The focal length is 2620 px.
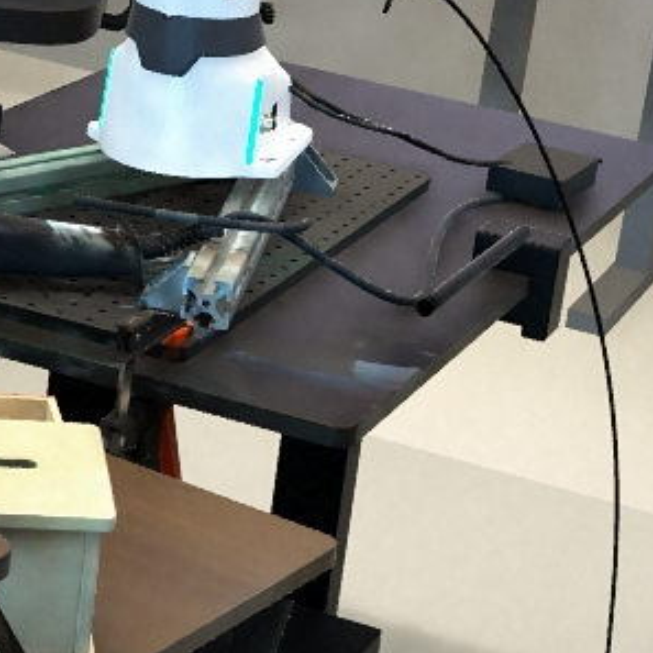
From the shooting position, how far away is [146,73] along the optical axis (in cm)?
225.7

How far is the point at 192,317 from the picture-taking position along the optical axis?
6.858 ft

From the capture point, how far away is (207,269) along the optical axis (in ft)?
6.89

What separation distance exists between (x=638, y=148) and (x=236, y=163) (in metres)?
0.70

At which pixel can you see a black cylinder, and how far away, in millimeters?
(64, 249), 2114 millimeters

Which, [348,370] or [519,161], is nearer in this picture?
[348,370]

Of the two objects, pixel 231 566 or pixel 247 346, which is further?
pixel 247 346

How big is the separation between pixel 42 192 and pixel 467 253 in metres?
0.39

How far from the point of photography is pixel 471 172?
2.66 metres

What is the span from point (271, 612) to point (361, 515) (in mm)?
1841

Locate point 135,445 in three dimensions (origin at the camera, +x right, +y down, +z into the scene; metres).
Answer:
(-0.148, 0.092, 2.029)

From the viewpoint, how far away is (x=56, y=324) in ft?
6.79

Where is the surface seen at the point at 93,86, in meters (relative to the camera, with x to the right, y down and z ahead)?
(-0.248, -0.255, 2.781)

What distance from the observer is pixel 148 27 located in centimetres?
224.5

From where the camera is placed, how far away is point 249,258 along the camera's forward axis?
2.17 m

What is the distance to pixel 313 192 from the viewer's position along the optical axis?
2.47 m

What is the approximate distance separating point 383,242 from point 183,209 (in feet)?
0.61

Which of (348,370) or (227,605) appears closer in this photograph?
(227,605)
